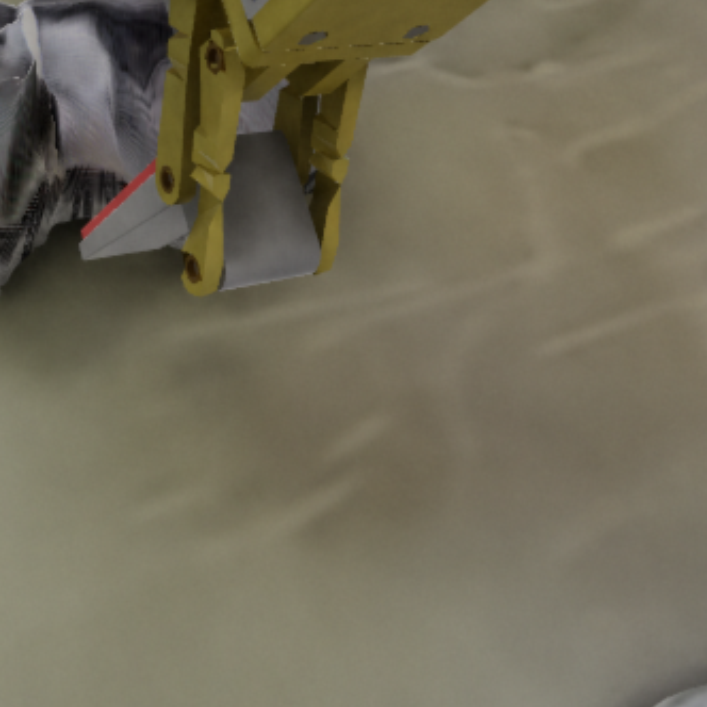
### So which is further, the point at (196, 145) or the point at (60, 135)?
The point at (60, 135).

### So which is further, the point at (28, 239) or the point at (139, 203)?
The point at (28, 239).

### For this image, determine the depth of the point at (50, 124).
Around 28.0 centimetres.

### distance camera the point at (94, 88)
Around 29.4 centimetres.

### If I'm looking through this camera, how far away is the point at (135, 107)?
Around 30.4 centimetres.

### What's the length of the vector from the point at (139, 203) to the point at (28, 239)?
Around 8.2 centimetres.

